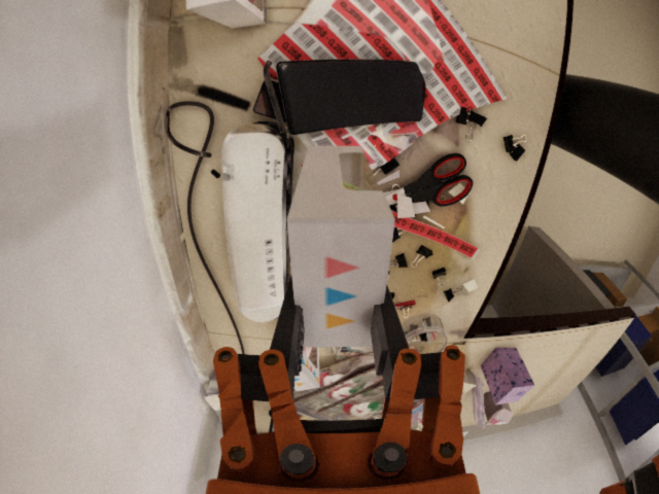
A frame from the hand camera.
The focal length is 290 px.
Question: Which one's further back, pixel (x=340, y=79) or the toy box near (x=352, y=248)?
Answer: Pixel (x=340, y=79)

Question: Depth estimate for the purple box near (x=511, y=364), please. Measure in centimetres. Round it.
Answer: 60 centimetres

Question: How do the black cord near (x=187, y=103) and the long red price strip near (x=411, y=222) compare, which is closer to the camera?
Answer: The black cord

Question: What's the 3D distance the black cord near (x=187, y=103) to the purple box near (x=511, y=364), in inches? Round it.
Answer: 34 inches

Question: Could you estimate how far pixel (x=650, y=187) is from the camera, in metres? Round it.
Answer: 0.21 metres

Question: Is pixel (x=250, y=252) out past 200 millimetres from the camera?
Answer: Yes

